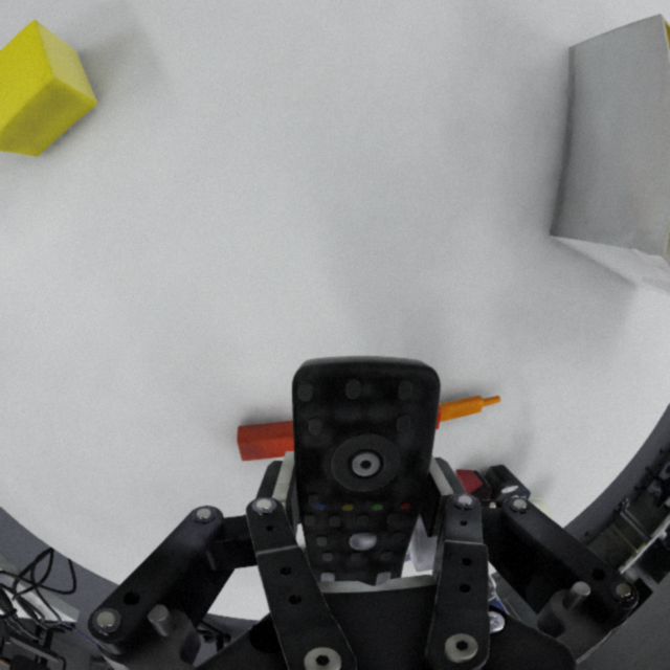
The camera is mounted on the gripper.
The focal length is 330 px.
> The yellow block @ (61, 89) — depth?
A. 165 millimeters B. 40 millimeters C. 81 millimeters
C
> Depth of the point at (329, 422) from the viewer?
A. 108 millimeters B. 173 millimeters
A
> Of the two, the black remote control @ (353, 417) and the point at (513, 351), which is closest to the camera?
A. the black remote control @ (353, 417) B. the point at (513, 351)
A
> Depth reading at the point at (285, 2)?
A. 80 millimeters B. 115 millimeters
B
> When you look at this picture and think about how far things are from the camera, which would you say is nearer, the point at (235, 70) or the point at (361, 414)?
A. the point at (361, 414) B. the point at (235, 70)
A
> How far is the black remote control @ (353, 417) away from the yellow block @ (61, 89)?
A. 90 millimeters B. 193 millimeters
B
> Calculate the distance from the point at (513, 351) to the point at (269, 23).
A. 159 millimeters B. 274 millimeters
B
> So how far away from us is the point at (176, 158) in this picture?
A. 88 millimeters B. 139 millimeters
B
